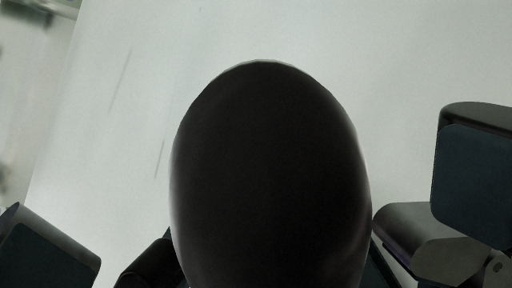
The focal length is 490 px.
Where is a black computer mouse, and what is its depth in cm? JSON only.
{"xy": [243, 210], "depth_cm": 14.1}
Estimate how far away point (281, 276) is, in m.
0.152
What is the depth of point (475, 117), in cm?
9.8
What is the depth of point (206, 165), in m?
0.141
